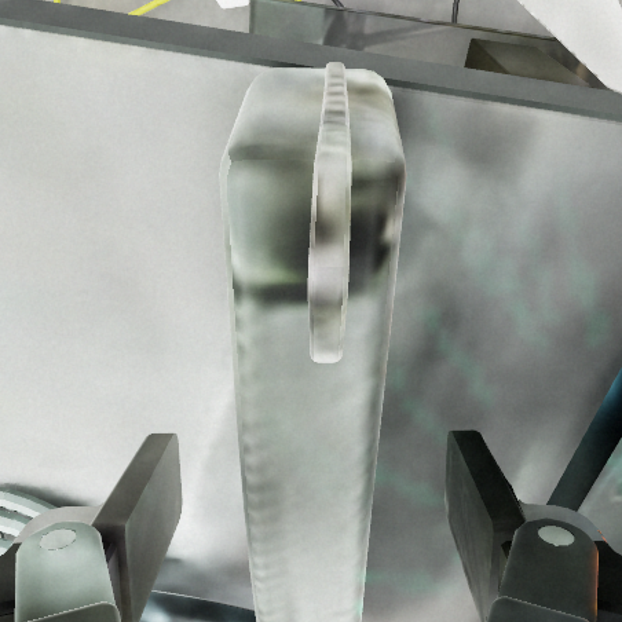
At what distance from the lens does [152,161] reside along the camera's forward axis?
11.5 cm

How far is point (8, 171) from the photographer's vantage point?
11.7 cm

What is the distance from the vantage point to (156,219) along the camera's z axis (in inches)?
4.81

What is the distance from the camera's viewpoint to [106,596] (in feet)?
0.255

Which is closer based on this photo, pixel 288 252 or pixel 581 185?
pixel 288 252

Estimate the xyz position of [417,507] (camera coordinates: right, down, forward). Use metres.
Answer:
(0.031, 0.057, 0.173)

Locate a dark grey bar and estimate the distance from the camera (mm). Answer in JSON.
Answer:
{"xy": [300, 136], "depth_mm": 76}

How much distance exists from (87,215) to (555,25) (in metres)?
0.101

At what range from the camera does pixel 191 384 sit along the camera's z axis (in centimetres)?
14.7

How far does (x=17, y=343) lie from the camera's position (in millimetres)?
141

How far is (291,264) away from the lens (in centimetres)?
8.1

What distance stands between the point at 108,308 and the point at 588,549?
105 mm

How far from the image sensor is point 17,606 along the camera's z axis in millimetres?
77

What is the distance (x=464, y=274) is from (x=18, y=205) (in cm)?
9.3

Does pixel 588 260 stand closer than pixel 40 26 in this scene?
No

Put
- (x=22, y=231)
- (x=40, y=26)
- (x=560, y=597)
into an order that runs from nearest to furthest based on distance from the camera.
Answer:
(x=560, y=597), (x=40, y=26), (x=22, y=231)

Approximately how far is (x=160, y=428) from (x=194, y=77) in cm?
8.9

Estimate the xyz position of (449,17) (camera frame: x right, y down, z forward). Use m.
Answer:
(0.181, -0.383, 0.780)
